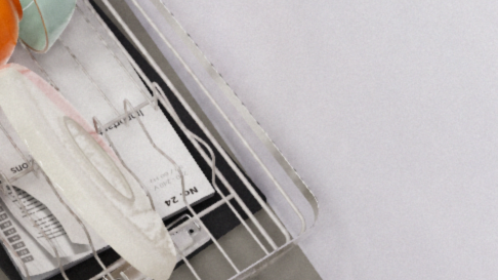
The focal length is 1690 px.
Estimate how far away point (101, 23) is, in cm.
145.8
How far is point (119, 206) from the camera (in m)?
1.25
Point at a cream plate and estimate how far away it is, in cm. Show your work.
Pixel: (98, 168)
Endpoints: (2, 65), (169, 275)
Size in pixels = √((169 - 2)² + (275 - 65)²) = 268 px
True size ≈ 20.1 cm
Depth = focal length · true size / size in pixels = 1690 · 20.1 / 268 = 126.8 cm
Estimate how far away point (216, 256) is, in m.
1.40
